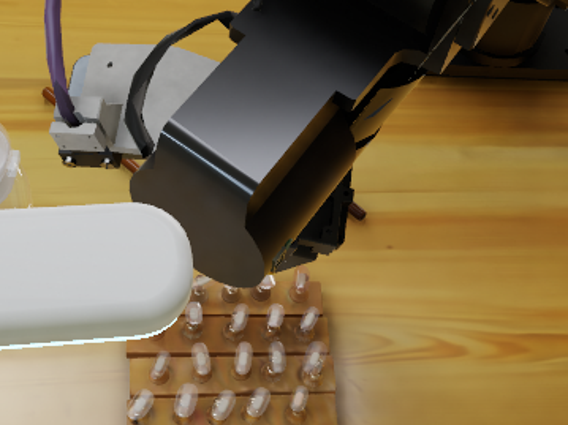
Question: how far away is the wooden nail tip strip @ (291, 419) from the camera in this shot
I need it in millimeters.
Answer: 585 millimeters

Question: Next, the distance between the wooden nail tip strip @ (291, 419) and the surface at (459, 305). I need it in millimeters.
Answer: 129 millimeters

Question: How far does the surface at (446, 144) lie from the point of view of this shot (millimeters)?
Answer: 704 millimeters

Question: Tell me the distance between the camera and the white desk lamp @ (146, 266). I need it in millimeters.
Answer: 254 millimeters

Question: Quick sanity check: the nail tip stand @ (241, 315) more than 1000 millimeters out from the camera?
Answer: nope

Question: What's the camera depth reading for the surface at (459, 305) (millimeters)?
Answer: 646 millimeters

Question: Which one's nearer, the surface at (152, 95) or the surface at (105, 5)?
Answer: the surface at (152, 95)

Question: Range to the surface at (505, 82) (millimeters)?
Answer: 736 millimeters

